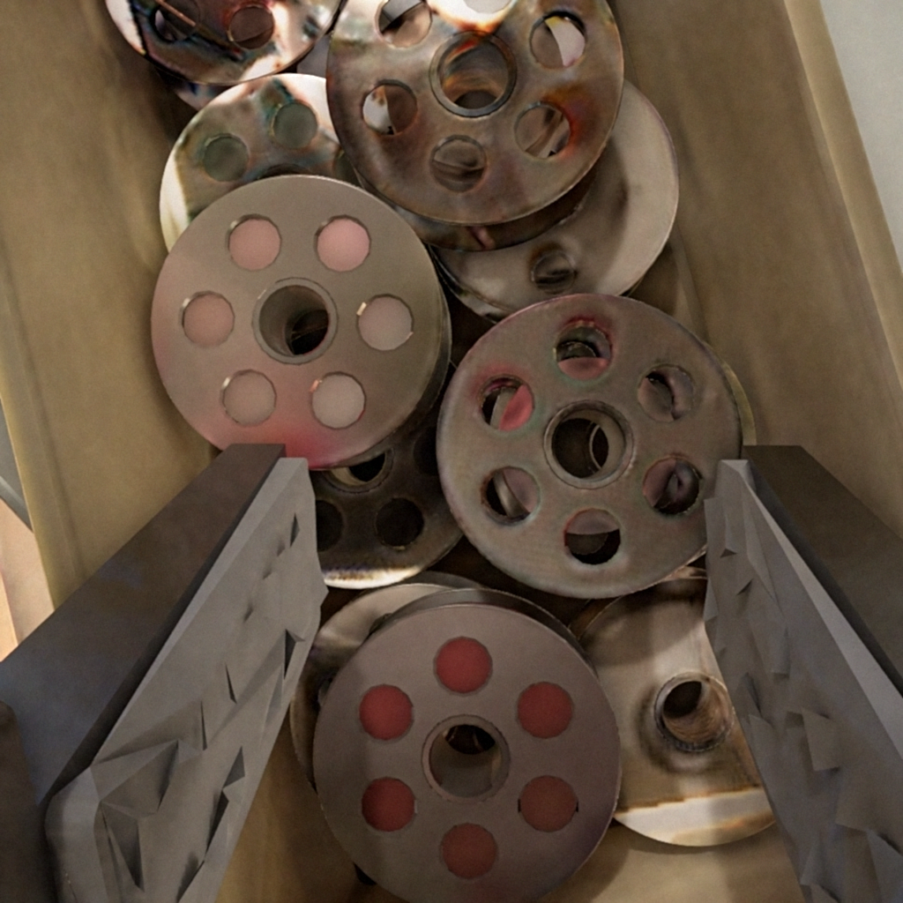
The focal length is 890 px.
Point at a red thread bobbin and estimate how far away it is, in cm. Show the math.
Location: (429, 684)
Edges: (313, 745), (620, 745)
Size in pixels = 620 − 313 = 307 px
Real size ≈ 2.6 cm
Depth = focal length × real size / size in pixels = 890 × 2.6 / 307 = 7.5 cm
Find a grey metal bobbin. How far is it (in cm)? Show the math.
Location: (619, 365)
Edges: (529, 586), (641, 302)
Size in pixels = √((641 − 529)² + (586 − 302)²) = 305 px
Real size ≈ 2.6 cm
Depth = focal length × real size / size in pixels = 890 × 2.6 / 305 = 7.6 cm
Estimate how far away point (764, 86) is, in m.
0.065
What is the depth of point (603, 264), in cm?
8.7
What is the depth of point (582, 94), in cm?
7.7
